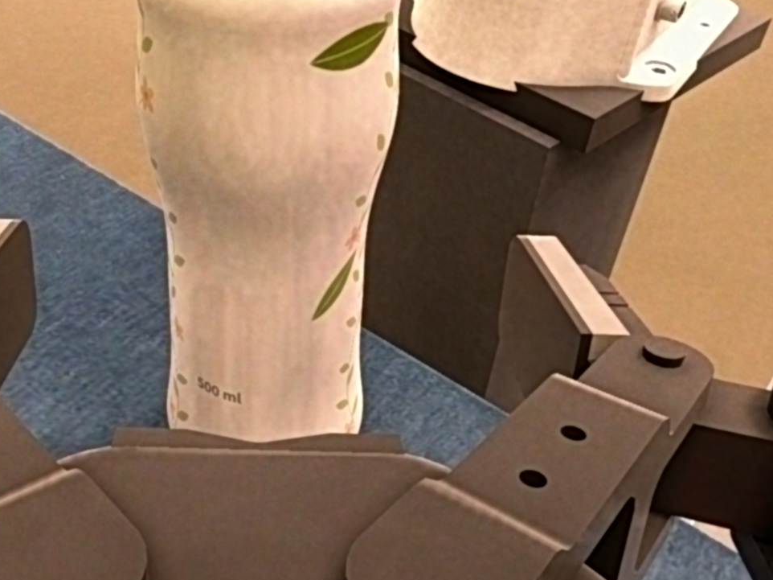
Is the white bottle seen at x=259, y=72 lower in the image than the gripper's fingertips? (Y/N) N
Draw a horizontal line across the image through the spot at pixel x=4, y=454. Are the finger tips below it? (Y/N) N
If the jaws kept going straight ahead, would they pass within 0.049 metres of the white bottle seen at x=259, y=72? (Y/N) Y
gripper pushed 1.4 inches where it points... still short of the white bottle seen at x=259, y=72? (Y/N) N
